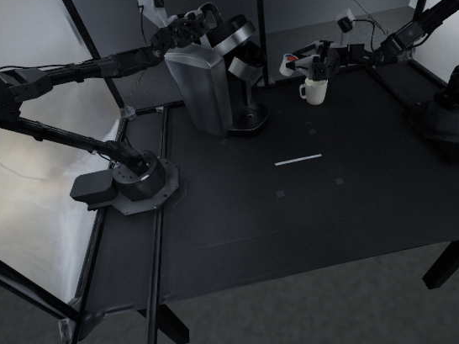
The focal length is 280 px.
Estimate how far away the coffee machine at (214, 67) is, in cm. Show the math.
Real size ≈ 34.6 cm
Edges: (187, 108), (246, 19)
Size in the image = √((246 - 187)² + (108 - 19)²) = 107 px
Distance from the camera = focal length × real size / size in the image = 280 × 34.6 / 107 = 90.5 cm
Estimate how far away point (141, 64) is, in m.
0.653
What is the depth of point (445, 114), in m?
0.782
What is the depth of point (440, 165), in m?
0.783
